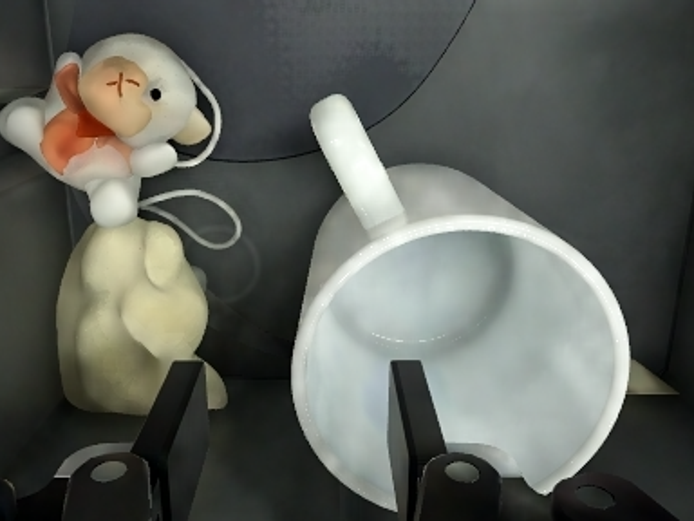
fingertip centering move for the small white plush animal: Left 7.1cm, up 5.2cm
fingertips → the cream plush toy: 8.9cm
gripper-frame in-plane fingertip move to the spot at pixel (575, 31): Right 8.6cm, up 8.0cm
